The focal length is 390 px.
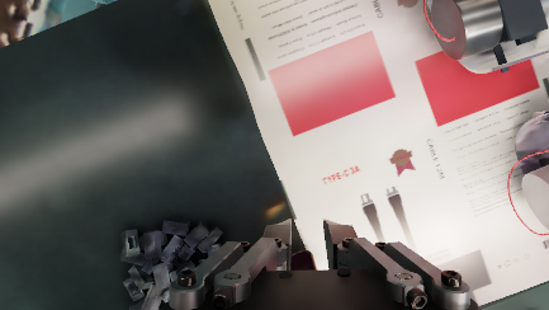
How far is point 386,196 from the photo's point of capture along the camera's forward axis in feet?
1.054

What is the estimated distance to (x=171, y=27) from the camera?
0.304m

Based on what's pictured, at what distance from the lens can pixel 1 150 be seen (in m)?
0.325

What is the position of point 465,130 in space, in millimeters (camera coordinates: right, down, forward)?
(157, -21, 310)

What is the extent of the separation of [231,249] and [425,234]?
232mm

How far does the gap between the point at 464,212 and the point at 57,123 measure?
340 millimetres

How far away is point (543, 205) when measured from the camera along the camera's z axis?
11.10 inches

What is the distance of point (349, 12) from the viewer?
297 mm

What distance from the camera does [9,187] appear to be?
33.0 centimetres

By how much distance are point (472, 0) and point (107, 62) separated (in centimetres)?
27.2

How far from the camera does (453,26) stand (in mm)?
252

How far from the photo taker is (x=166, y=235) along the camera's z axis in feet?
1.093

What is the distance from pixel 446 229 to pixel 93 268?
0.295 metres

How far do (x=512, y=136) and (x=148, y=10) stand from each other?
311mm

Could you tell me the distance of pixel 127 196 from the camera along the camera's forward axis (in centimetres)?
32.9

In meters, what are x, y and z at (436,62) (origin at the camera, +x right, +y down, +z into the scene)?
(0.132, -0.075, 0.302)

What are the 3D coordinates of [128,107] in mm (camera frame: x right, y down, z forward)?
(-116, -39, 316)

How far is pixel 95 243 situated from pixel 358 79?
0.253 metres
